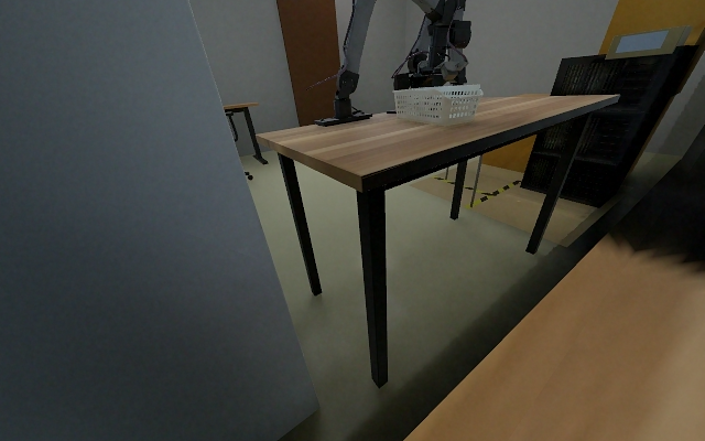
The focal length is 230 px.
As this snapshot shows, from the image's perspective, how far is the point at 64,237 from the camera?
0.844 feet

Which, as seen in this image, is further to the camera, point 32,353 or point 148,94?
point 32,353

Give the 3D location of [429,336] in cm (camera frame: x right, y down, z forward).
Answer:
(29.5, 44.7, 87.9)

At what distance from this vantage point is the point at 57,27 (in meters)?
0.203

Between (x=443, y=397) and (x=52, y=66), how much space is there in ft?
3.344

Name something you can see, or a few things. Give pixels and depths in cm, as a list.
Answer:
- white plastic basket [444,113]: 57.4 cm

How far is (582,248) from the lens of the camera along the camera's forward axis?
1231 mm

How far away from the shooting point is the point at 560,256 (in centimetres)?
119.4

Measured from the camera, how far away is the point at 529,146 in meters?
2.063

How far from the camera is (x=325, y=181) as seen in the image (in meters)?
2.395

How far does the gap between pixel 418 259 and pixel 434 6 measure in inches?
40.95

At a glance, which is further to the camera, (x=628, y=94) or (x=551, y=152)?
(x=551, y=152)

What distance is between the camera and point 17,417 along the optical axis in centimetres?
29.8

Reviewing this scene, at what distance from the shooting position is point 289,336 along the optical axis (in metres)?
0.515

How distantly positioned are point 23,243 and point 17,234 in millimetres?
11

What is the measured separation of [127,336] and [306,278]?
881 mm

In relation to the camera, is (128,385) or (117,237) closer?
(117,237)

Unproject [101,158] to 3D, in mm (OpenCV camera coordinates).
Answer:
(-273, -68, 249)
